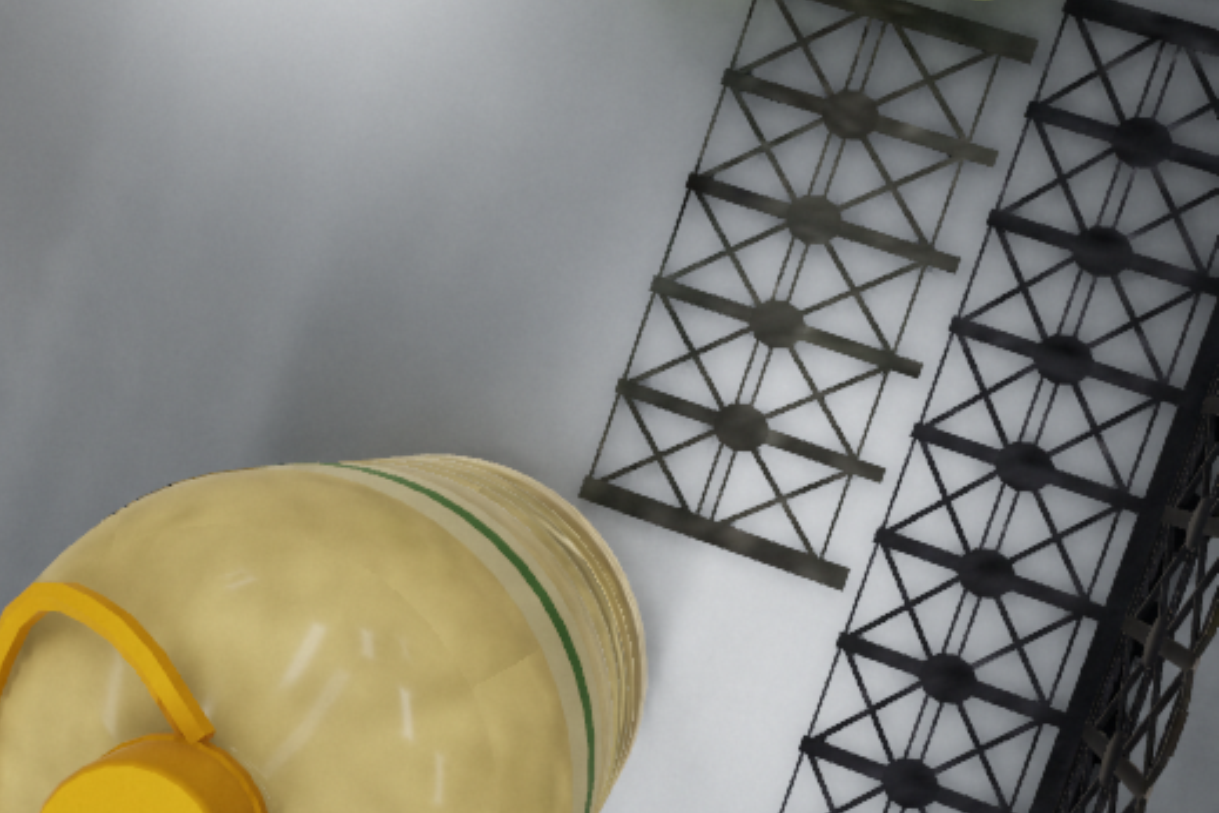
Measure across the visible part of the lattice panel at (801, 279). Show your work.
True span: about 22.4 cm
Edges: (707, 542), (901, 0)
Apparent span = sqrt((901 - 707)^2 + (542 - 0)^2) = 576 px
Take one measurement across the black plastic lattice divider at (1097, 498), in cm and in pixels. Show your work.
True span: about 12.1 cm
Edges: (911, 432), (1209, 539)
Apparent span = sqrt((1209 - 911)^2 + (539 - 432)^2) = 317 px
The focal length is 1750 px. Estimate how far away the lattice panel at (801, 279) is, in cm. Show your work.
Distance = focal length * true span / apparent span = 1750 * 22.4 / 576 = 68.1 cm
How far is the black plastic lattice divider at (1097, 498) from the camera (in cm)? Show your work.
Distance = focal length * true span / apparent span = 1750 * 12.1 / 317 = 66.8 cm
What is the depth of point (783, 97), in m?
0.686
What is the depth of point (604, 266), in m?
0.702
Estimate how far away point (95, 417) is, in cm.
74.4
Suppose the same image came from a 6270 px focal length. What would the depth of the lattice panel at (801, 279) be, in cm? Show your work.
Distance = focal length * true span / apparent span = 6270 * 22.4 / 576 = 243.8 cm
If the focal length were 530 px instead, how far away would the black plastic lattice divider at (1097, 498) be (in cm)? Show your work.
Distance = focal length * true span / apparent span = 530 * 12.1 / 317 = 20.2 cm
